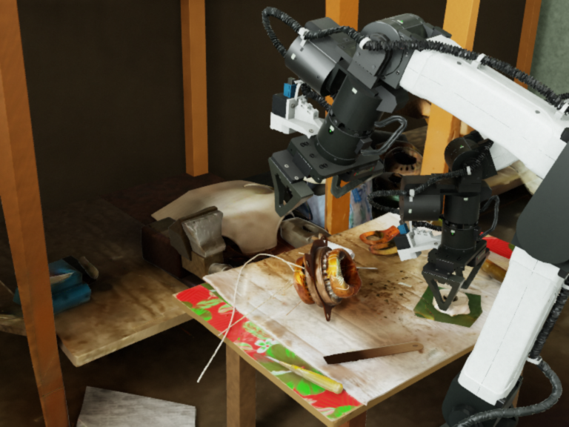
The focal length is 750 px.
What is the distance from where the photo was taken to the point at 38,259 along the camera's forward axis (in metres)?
1.266

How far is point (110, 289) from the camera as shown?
152.1 cm

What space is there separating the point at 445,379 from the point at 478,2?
0.807 metres

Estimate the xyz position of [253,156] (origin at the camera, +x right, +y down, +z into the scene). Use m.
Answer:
(-0.096, -0.172, 2.272)

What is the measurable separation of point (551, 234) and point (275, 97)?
0.389 m

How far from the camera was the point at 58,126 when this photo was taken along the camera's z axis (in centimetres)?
181.6

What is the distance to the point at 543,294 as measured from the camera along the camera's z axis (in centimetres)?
76.4

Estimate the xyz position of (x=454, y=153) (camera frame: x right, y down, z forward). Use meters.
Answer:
(0.265, -0.094, 1.169)

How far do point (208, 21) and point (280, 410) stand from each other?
1047 millimetres

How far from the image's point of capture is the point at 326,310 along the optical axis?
1243mm

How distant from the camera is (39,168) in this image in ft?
5.970

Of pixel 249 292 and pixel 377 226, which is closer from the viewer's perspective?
pixel 249 292

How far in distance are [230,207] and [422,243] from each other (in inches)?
20.60

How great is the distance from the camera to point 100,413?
1504mm

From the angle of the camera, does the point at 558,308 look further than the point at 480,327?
No

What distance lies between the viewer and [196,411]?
153.7 centimetres

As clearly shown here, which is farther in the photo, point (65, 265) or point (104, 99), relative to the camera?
point (104, 99)
